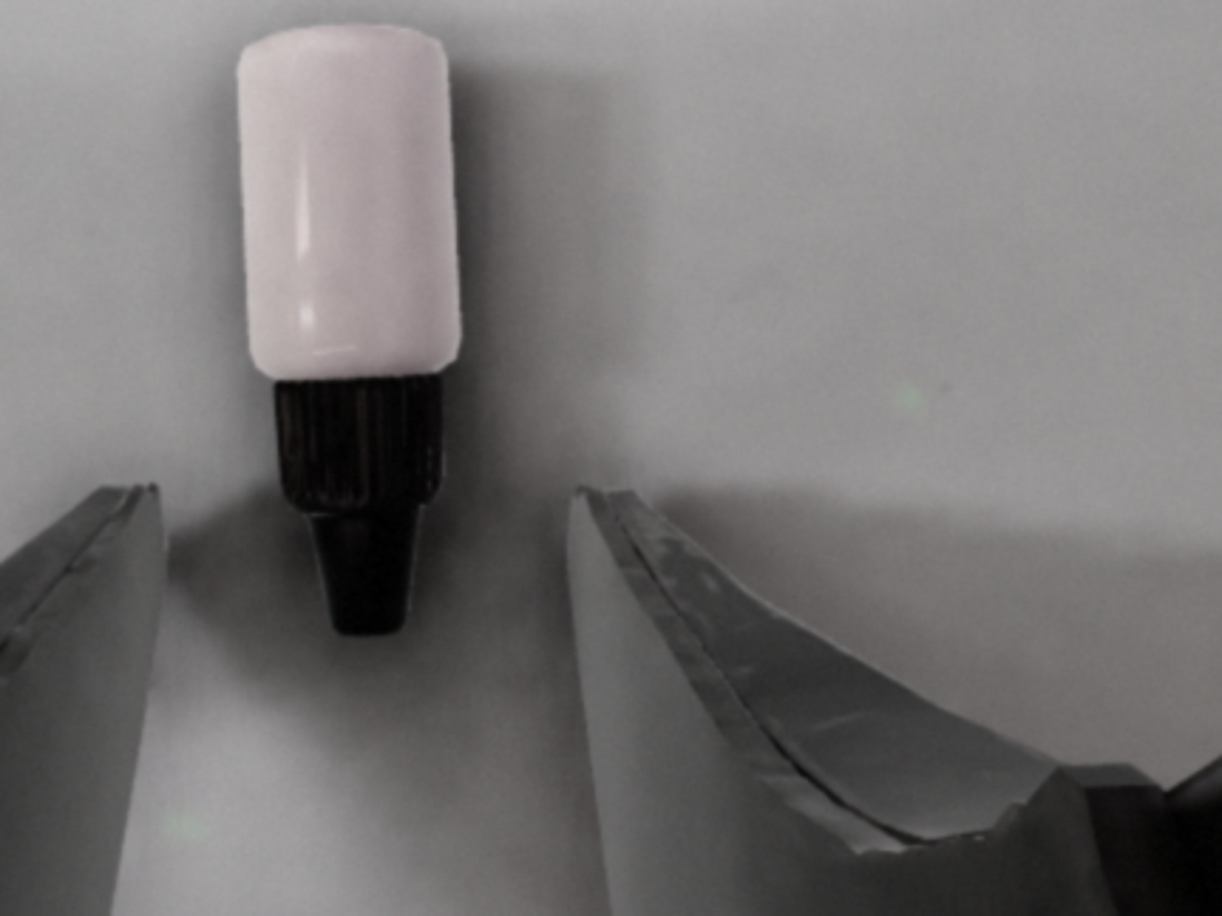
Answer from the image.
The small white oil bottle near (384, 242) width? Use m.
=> 0.019 m or so.
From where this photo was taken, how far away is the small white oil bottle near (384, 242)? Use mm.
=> That's 134 mm.
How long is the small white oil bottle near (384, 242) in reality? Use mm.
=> About 31 mm.
